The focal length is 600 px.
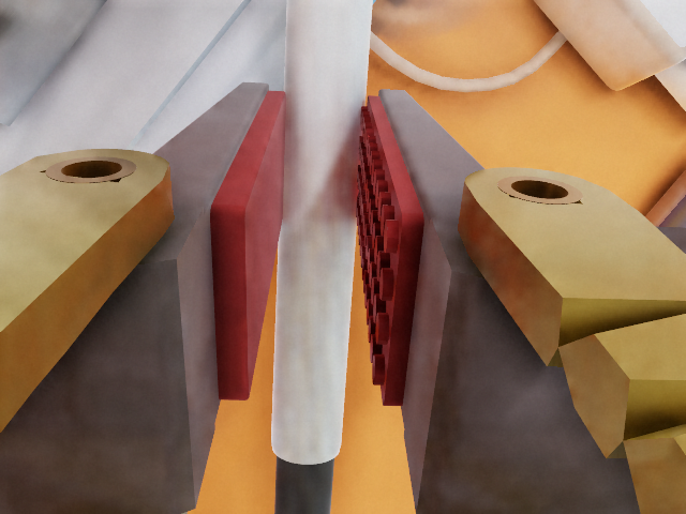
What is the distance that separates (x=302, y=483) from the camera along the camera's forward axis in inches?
4.42

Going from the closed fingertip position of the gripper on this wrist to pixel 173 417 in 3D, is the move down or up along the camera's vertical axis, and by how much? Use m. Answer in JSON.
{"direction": "down", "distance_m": 0.030}

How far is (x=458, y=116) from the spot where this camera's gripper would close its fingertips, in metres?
0.061

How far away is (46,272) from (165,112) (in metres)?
0.121

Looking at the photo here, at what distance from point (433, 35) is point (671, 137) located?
0.222 ft

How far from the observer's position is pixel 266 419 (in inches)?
6.10

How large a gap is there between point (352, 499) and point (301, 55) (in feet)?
0.372

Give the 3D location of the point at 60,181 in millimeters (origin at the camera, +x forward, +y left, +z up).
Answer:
(40, 19, 5)

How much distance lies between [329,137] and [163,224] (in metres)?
0.062

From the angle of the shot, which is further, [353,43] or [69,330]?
[353,43]

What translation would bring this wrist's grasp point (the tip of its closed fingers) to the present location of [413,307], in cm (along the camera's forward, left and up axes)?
(-4.8, -1.0, -2.2)

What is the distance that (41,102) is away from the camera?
0.134 meters

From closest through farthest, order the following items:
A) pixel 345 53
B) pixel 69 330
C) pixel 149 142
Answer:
pixel 69 330 → pixel 345 53 → pixel 149 142

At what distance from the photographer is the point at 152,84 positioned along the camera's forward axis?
137 millimetres

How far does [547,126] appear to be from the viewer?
0.509 feet

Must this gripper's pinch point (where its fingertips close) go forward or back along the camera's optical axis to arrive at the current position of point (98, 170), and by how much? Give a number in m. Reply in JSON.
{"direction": "back", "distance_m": 0.060}

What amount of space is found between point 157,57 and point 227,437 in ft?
0.309

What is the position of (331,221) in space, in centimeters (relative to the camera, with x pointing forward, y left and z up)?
(10.3, 0.2, 0.6)

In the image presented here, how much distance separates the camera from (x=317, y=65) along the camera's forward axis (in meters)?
0.099

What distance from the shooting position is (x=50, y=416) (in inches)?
1.78

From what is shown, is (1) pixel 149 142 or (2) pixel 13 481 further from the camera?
(1) pixel 149 142

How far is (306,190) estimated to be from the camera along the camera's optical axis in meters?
0.102

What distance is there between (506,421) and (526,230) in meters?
0.017

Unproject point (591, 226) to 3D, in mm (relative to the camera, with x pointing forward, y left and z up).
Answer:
(38, -15, 2)

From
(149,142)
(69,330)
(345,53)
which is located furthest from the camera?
(149,142)

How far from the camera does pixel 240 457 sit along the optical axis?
15.5 centimetres

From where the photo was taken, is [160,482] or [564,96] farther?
[564,96]
